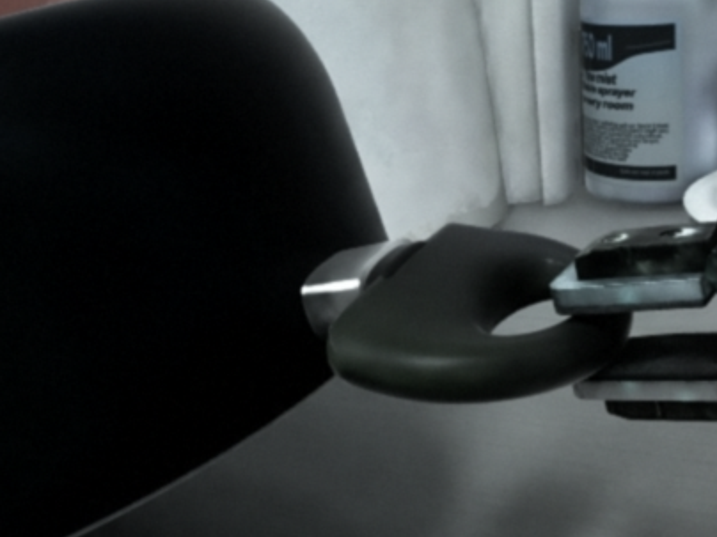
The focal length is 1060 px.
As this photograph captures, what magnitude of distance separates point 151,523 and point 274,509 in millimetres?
41

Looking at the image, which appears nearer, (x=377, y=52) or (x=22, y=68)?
(x=22, y=68)

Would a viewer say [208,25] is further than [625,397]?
Yes

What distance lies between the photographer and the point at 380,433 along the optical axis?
413 millimetres

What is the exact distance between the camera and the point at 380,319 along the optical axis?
23.6 cm

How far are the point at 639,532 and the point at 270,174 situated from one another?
169 millimetres

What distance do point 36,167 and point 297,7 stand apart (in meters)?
0.371

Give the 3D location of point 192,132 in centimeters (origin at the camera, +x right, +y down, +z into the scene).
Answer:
(-3.7, -3.1, 24.2)

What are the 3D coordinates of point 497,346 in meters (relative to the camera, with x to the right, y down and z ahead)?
(0.029, 0.017, 0.224)

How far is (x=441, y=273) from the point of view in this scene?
257 mm

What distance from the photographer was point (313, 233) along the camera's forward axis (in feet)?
0.883

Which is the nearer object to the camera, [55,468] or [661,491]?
[55,468]

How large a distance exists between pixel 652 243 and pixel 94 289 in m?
0.117

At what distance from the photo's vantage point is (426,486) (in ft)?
1.222

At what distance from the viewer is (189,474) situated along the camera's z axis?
0.238 m

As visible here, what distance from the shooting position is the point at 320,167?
10.97 inches

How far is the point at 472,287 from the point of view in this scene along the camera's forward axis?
0.827 ft
